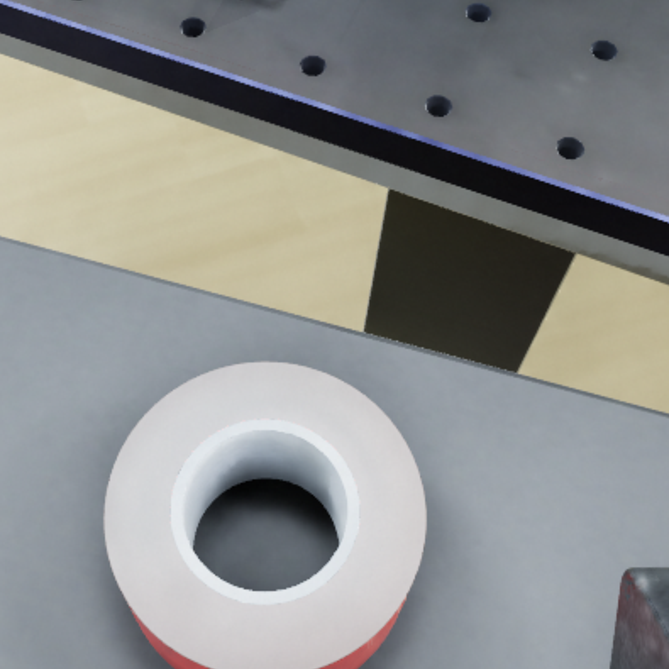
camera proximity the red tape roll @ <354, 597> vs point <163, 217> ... red tape roll @ <354, 597>
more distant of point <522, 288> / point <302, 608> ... point <522, 288>
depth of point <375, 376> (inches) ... 8.3
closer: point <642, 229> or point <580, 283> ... point <642, 229>
